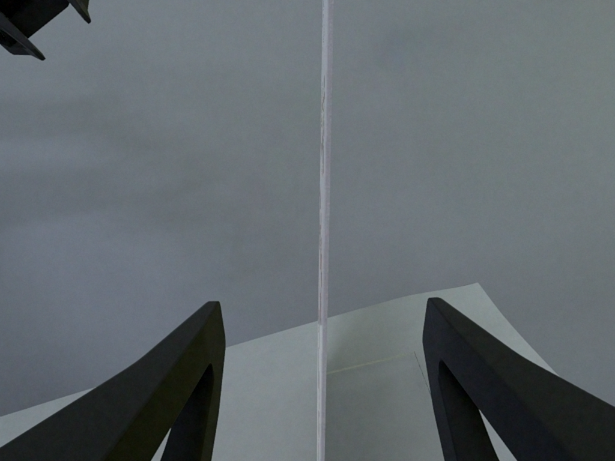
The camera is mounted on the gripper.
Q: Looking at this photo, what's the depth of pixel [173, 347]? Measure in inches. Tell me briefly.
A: 3.4 inches, roughly.
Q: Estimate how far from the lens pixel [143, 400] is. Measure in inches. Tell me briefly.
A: Depth: 2.7 inches.
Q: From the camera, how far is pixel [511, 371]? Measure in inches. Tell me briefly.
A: Around 2.9 inches.
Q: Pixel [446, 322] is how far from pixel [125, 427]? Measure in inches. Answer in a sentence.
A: They're about 2.5 inches apart.
